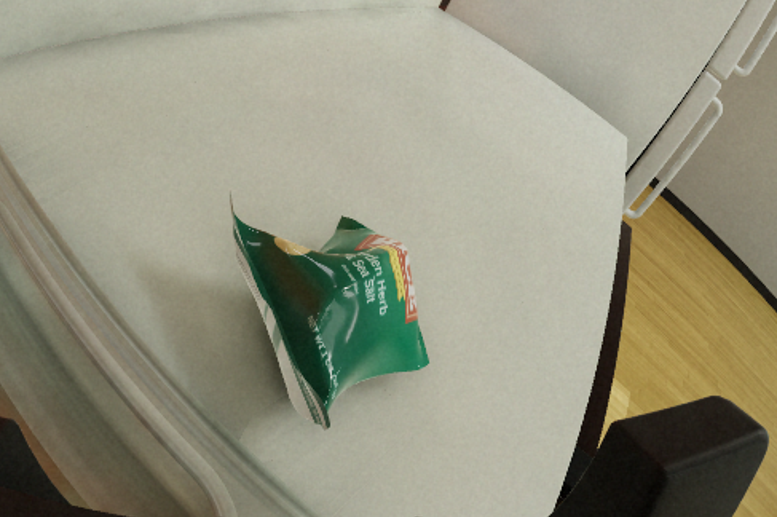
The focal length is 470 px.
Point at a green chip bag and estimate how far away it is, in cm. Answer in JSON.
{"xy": [324, 318], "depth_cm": 21.8}
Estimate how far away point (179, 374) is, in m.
0.244
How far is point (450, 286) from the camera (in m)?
0.377
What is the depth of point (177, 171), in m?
0.362
